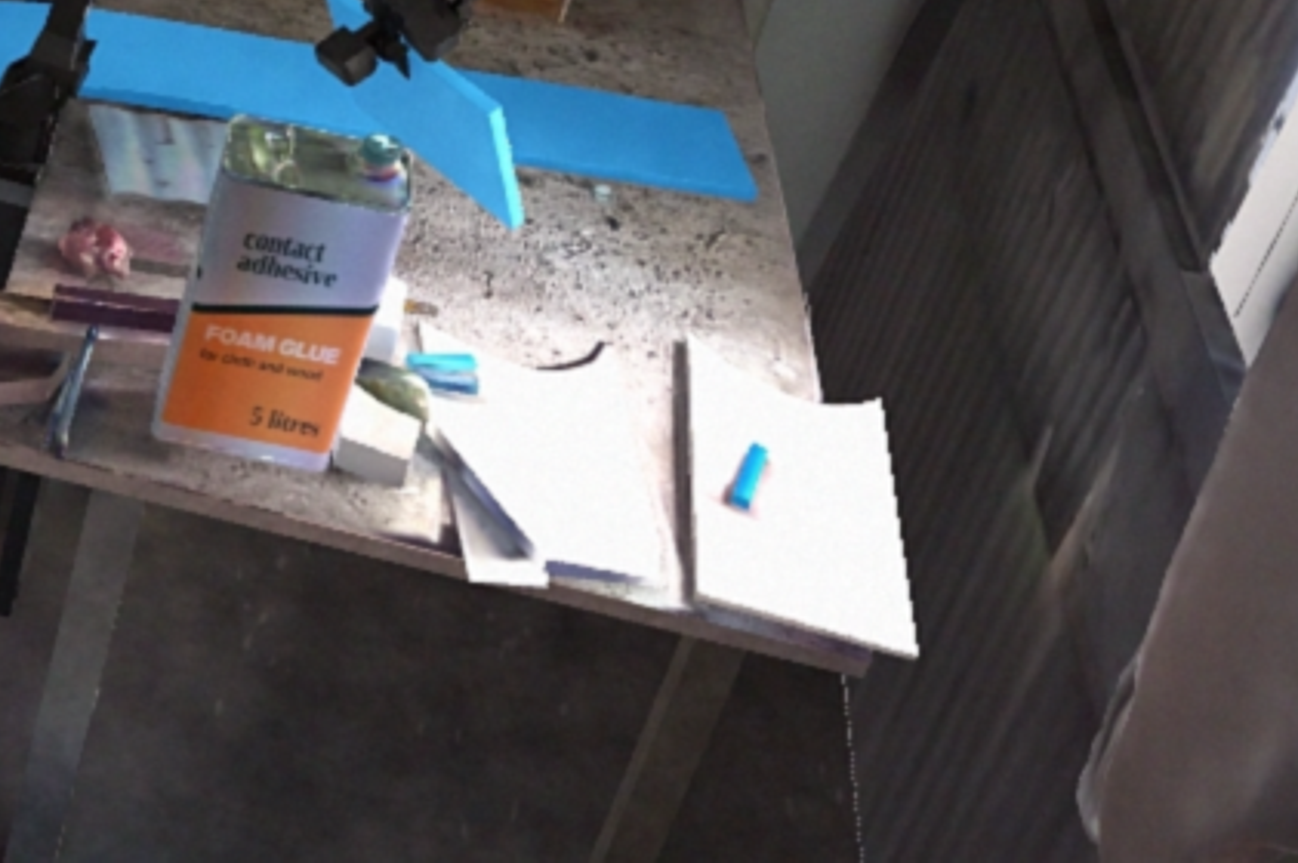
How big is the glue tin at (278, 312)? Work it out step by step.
Actual span ~ 31.9 cm
Edges: (240, 455), (328, 132)
Apparent span = sqrt((328 - 240)**2 + (455 - 132)**2) = 335 px
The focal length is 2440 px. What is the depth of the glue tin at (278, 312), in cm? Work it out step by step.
Distance = focal length * actual span / apparent span = 2440 * 31.9 / 335 = 232.3 cm
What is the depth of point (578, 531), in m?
2.318
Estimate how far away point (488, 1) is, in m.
3.211
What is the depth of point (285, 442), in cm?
227.9
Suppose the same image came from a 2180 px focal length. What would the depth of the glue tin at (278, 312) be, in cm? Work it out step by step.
Distance = focal length * actual span / apparent span = 2180 * 31.9 / 335 = 207.6 cm
